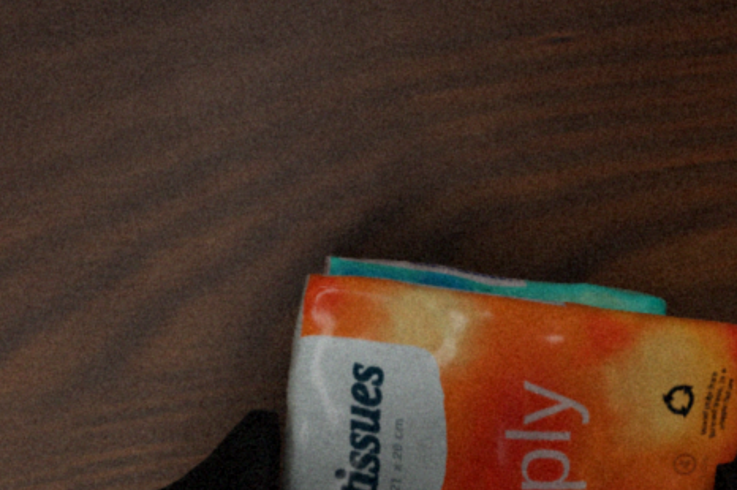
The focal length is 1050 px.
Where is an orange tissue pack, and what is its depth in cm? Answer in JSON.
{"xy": [418, 482], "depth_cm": 15.9}
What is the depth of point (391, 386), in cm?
15.8
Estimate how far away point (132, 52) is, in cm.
21.7
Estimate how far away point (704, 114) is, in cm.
23.8
